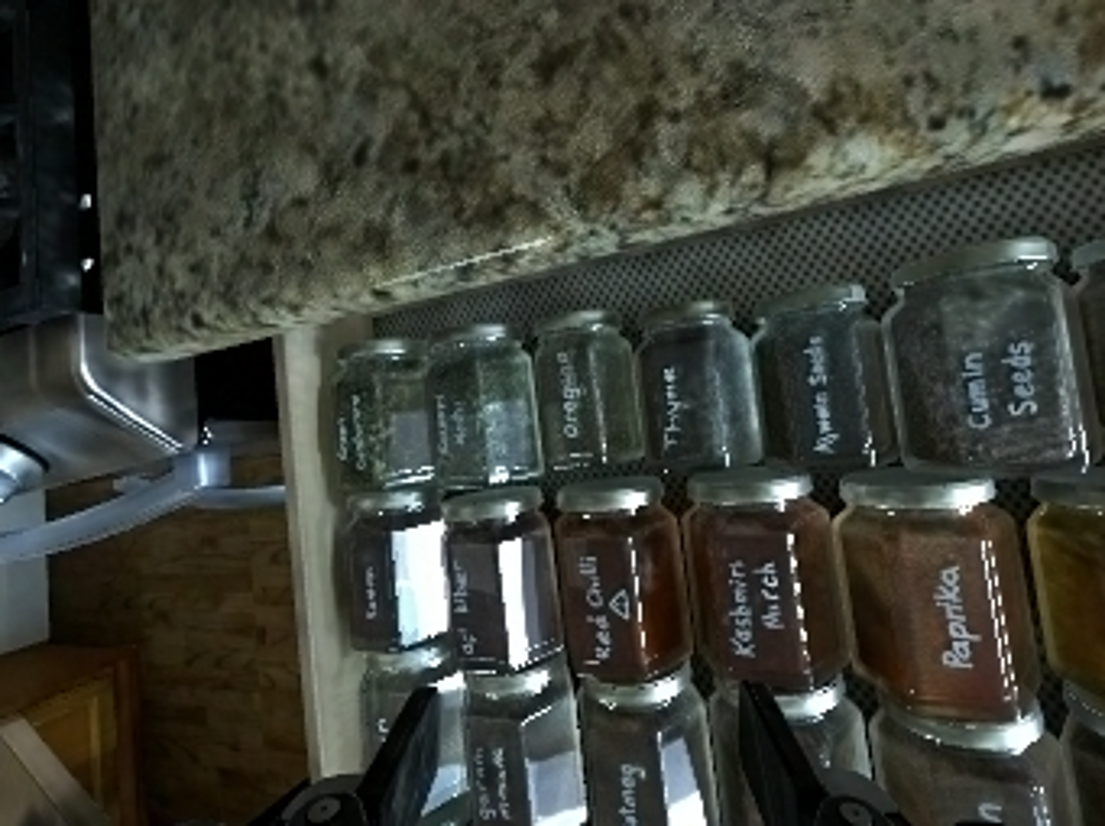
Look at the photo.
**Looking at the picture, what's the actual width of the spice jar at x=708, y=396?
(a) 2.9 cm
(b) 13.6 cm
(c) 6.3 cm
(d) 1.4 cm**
c

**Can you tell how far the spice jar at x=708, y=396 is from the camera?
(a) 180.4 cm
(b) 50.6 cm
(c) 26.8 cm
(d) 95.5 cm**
c

